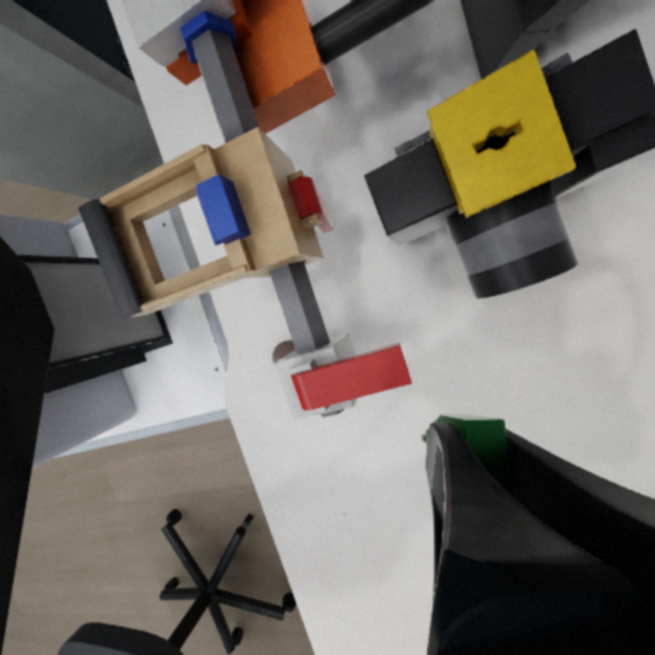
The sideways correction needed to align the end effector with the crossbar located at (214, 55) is 10cm to the left.
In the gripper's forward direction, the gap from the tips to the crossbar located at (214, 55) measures 5cm.
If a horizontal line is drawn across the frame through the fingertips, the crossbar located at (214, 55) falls above it.
